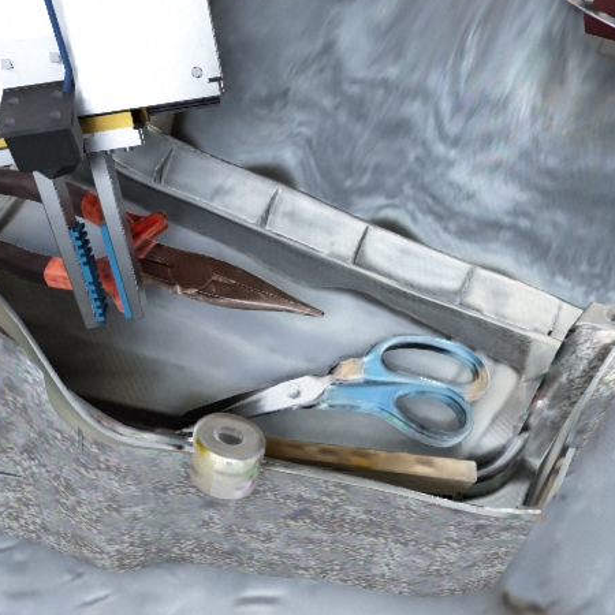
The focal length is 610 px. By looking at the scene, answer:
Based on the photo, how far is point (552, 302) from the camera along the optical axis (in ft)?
1.245

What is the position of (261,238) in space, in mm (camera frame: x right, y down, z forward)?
(-28, -43, 386)

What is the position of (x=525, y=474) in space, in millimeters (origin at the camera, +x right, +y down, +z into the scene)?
(121, 93, 331)

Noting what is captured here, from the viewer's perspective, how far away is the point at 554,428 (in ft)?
1.137

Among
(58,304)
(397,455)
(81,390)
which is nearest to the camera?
(397,455)

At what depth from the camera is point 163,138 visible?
40.2cm

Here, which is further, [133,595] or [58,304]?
[58,304]

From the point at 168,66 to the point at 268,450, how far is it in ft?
0.592

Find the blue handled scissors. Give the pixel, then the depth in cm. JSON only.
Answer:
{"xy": [356, 392], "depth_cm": 33.9}

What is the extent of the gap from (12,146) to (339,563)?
245 mm

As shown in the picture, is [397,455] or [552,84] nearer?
[397,455]

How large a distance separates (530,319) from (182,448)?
230 millimetres

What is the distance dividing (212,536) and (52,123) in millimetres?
208

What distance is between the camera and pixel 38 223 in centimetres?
37.8

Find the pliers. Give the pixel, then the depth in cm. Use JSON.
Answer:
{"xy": [230, 283], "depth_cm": 32.9}

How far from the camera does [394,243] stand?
15.31 inches

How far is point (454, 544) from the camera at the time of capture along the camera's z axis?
295 mm

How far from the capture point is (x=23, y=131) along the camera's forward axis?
223 mm

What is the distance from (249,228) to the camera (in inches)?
15.21
